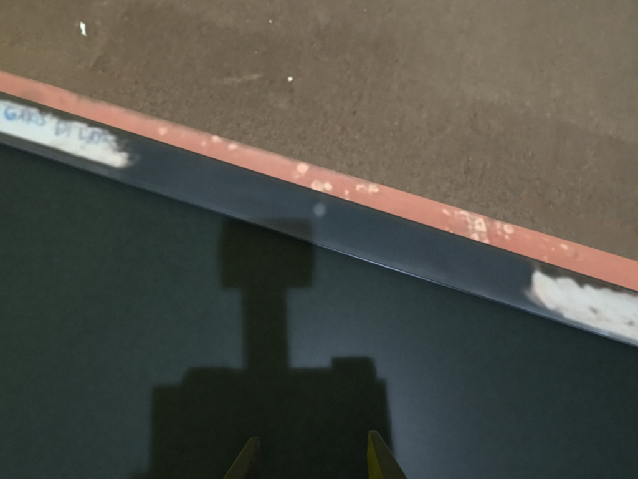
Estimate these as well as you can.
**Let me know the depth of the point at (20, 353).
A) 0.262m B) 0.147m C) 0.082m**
B

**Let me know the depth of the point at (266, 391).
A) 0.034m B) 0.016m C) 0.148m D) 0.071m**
C

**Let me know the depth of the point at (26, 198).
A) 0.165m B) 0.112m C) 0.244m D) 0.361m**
A

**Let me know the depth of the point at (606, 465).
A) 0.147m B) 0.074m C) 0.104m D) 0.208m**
A

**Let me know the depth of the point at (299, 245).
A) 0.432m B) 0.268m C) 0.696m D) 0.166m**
D

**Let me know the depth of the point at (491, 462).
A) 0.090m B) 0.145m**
B

